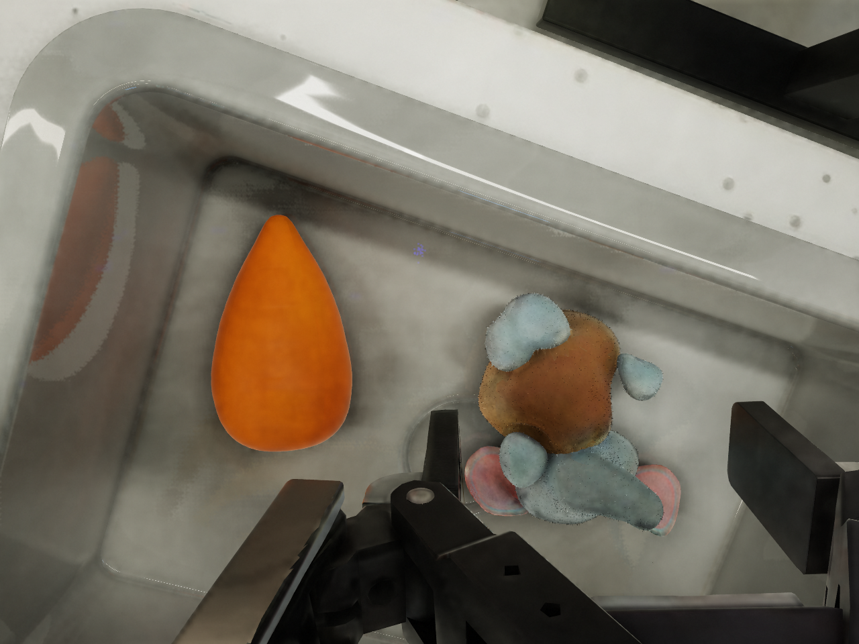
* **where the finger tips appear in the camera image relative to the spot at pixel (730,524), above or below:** Above.
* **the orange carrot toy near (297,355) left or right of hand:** Left.
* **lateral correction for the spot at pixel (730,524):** Right.
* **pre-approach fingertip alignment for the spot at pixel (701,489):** 5.5 cm to the right, 5.1 cm down.
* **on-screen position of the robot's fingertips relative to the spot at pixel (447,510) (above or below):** Above.
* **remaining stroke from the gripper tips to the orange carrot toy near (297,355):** 1.8 cm.
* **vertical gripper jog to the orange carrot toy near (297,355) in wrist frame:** 1.1 cm up.
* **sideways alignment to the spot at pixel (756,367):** 7.1 cm to the right.
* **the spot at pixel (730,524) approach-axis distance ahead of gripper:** 5.6 cm.
